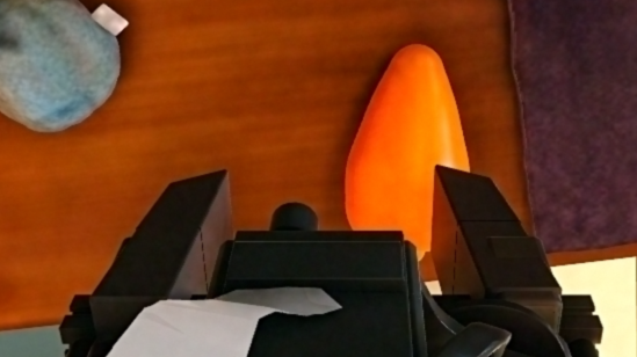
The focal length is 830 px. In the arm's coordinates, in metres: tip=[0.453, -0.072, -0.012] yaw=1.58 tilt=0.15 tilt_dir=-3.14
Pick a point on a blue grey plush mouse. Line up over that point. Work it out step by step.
Blue grey plush mouse: at (13, 21)
Where the gripper would land: (339, 143)
Error right in the image ≈ -0.082 m
Error up in the image ≈ 0.039 m
Image right, in the arm's axes = (cos(yaw), sin(yaw)) = (cos(1.58), sin(1.58)) = (-0.009, 1.000)
Image up, in the arm's axes = (-sin(yaw), cos(yaw)) = (-1.000, -0.009)
Move = error right × image right + error up × image up = -0.082 × (-0.009, 1.000) + 0.039 × (-1.000, -0.009) = (-0.038, -0.082) m
New position = tip + move = (0.453, -0.072) + (-0.038, -0.082) = (0.415, -0.154) m
Distance to move = √((-0.038)² + (-0.082)²) = 0.090 m
Lined up before moving (within 0.02 m)? 0.090 ≥ 0.02, so no
